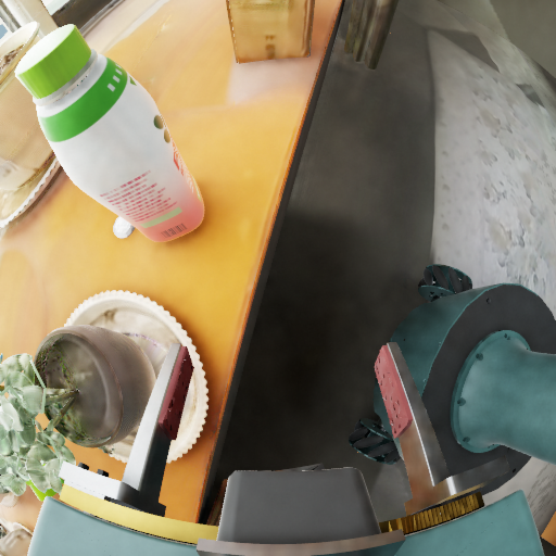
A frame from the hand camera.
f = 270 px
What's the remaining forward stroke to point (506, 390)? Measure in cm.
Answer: 7 cm.
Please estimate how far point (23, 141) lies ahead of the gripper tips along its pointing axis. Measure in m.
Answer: 0.15 m.
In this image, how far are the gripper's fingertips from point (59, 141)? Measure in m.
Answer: 0.14 m.
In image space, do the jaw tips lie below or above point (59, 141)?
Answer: Below.
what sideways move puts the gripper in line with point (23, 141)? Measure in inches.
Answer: Left by 11 in.
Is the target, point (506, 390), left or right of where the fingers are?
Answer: Right.
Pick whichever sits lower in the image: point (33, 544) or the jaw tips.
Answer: Point (33, 544).
